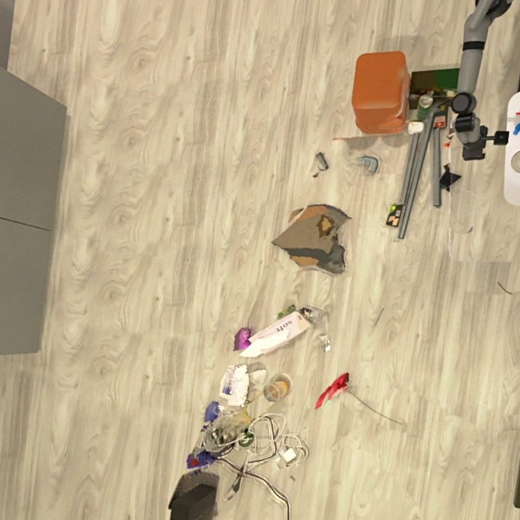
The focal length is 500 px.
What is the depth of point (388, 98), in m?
1.969
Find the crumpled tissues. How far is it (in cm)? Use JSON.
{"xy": [234, 394], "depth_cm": 246.0}
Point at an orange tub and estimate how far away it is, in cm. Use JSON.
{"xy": [380, 96], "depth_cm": 197.9}
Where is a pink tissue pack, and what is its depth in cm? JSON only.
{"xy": [273, 337], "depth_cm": 235.3}
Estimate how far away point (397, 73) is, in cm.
195.7
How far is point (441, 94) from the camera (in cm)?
209.0
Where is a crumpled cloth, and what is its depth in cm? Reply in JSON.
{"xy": [316, 239], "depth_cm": 230.1}
